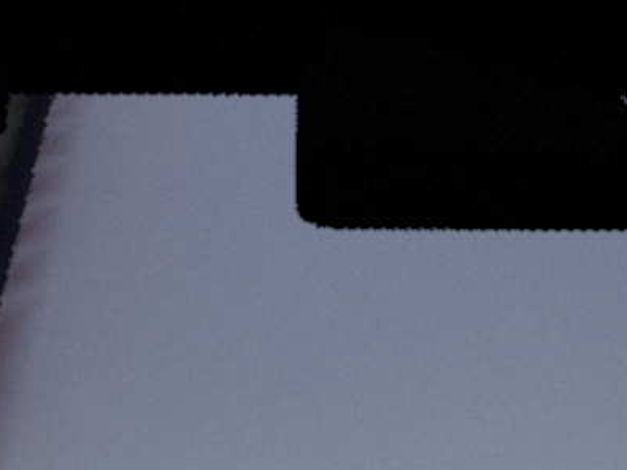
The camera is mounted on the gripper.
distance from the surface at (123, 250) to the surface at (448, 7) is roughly 2.5 cm
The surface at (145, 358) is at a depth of 7.9 cm.
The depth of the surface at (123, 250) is 7.3 cm.
